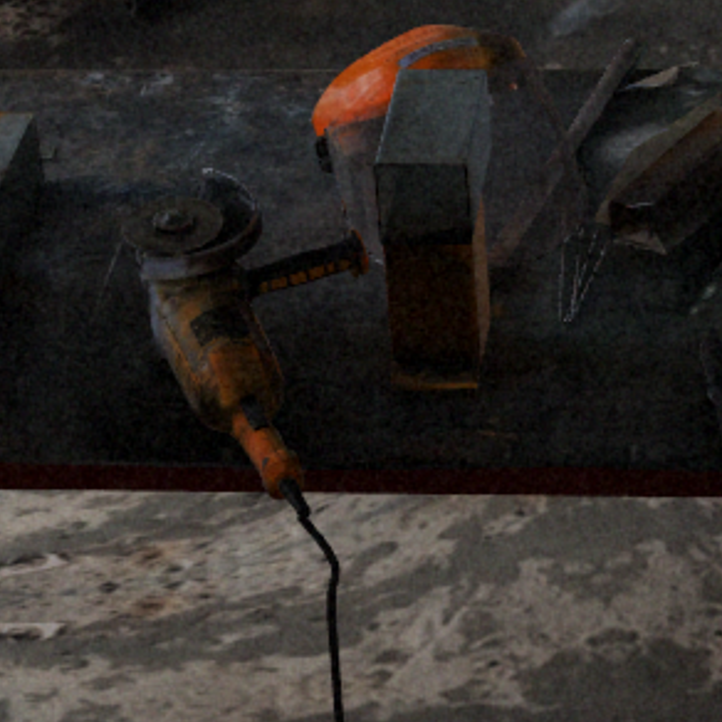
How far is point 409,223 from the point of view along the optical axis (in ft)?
14.018

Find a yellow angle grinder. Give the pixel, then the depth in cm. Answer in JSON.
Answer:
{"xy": [218, 293], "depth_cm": 436.4}

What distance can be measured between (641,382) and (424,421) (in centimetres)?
24.0

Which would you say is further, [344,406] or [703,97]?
[703,97]

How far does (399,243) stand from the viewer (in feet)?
13.917

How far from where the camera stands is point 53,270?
4.634 metres

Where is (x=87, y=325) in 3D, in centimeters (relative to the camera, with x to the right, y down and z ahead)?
(-30.7, -4.0, 452.7)

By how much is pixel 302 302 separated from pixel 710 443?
55.1 centimetres

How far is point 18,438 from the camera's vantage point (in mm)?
4340

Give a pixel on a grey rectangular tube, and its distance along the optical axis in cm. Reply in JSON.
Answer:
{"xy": [419, 127], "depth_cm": 425.3}

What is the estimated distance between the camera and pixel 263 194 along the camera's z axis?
4.744 meters

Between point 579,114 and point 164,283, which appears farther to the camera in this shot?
point 579,114

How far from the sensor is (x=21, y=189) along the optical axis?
15.445 feet

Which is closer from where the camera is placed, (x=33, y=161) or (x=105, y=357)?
(x=105, y=357)

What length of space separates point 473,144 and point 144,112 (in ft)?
2.640

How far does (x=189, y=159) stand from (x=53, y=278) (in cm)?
29.5

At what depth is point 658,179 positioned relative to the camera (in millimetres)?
4603

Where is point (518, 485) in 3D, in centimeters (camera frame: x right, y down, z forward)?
(16.5, 13.2, 424.4)

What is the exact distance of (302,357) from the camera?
174.50 inches
